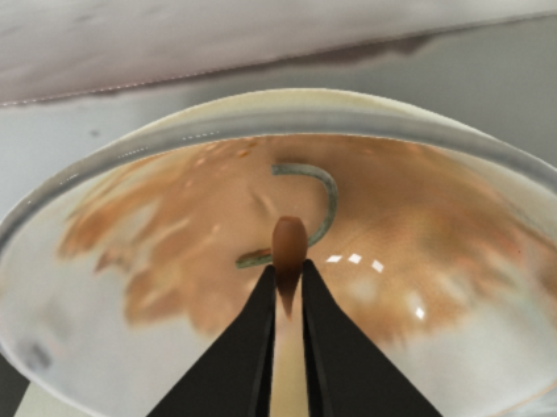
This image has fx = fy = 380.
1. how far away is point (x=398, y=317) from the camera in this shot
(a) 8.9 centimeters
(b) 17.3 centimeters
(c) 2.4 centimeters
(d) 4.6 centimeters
b
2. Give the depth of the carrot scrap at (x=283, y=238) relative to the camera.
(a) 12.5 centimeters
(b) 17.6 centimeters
a
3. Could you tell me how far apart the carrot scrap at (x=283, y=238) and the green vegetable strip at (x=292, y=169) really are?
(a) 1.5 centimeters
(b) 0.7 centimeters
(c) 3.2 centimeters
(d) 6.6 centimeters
c
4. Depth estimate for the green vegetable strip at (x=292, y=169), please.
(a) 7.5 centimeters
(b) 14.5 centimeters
b
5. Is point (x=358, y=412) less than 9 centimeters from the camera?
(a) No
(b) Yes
b
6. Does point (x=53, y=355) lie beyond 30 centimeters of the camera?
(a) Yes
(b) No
b
